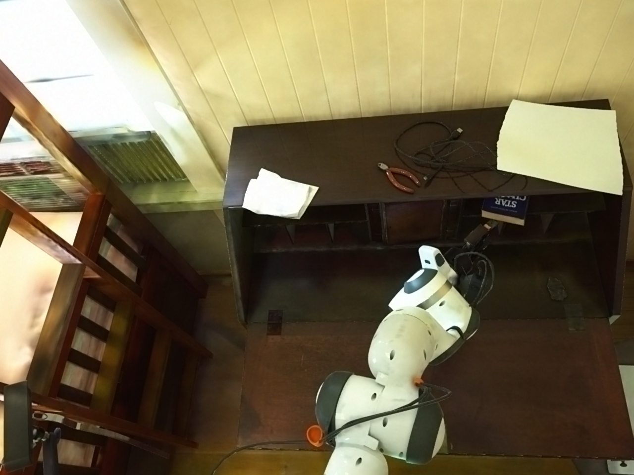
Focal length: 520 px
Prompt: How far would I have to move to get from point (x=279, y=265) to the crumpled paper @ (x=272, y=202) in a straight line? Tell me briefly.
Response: The estimated distance from the crumpled paper @ (x=272, y=202) to point (x=279, y=265) is 0.9 feet.

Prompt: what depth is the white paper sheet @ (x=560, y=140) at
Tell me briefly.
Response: The z-distance from the camera to the white paper sheet @ (x=560, y=140) is 4.2 feet.

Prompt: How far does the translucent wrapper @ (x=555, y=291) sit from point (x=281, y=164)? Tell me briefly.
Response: Taking depth into account, point (x=281, y=164) and the translucent wrapper @ (x=555, y=291) are 2.6 feet apart.

